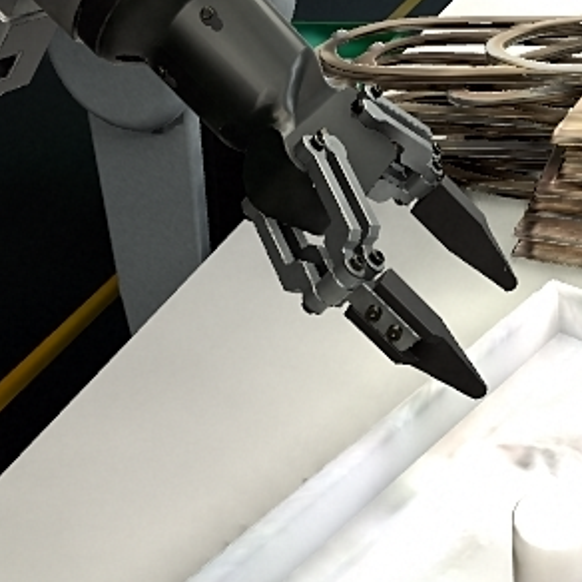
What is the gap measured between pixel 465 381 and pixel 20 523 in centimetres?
32.8

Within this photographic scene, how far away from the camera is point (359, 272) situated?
277 mm

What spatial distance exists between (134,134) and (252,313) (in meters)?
0.307

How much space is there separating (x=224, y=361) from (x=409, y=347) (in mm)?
333

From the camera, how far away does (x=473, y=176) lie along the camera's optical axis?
0.770 meters

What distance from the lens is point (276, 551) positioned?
427 millimetres

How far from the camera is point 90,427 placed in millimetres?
580

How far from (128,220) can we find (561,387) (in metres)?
0.574

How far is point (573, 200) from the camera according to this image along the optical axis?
0.641m

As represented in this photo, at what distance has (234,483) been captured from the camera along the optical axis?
1.668 ft

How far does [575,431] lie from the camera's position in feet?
1.595

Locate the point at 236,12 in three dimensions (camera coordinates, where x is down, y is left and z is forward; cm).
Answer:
(-9.5, 1.7, 31.0)

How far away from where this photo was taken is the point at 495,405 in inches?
20.45

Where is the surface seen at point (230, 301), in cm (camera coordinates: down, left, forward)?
(1.0, 4.7, 68.4)

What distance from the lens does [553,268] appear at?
0.647 meters

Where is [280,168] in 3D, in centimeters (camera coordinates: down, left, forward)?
(-4.1, 0.3, 29.4)
